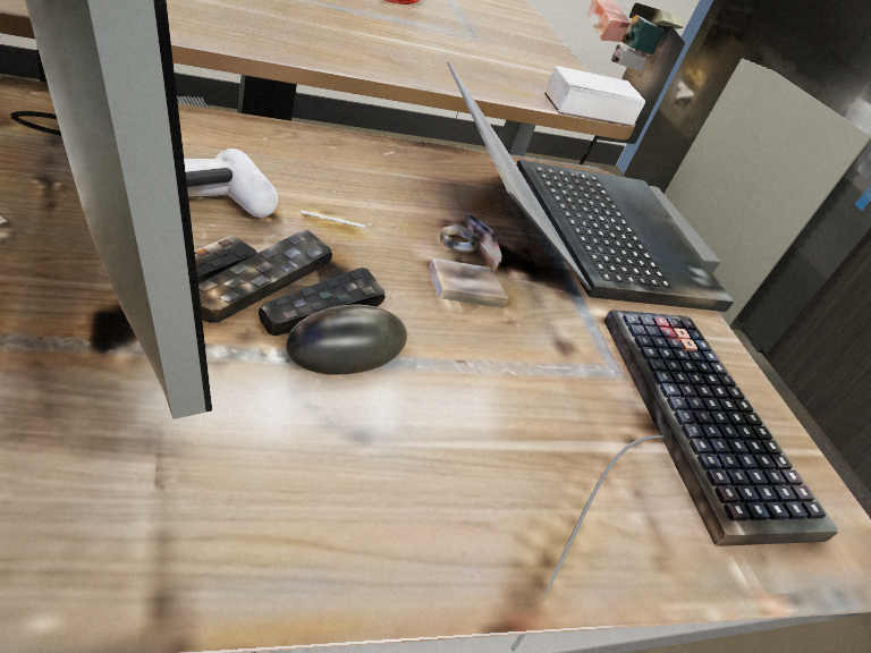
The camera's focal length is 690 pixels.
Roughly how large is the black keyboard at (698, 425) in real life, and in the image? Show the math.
True span ≈ 29.4 cm
Opposite edges: (617, 309), (781, 544)
Apparent span = √((781 - 617)² + (544 - 309)²) = 287 px
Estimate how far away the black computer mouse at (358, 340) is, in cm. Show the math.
True span ≈ 11.3 cm
Opposite edges: (287, 340), (407, 340)
Apparent span = 407 - 287 = 120 px
Distance from the camera = focal length · true span / apparent span = 690 · 11.3 / 120 = 65.0 cm
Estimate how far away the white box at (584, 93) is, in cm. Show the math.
True span ≈ 15.5 cm
Opposite edges: (546, 86), (642, 106)
Apparent span = √((642 - 546)² + (106 - 86)²) = 98 px
Distance from the camera = focal length · true span / apparent span = 690 · 15.5 / 98 = 109.1 cm
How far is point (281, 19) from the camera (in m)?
1.03
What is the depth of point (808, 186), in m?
2.14
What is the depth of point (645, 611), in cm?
52.9
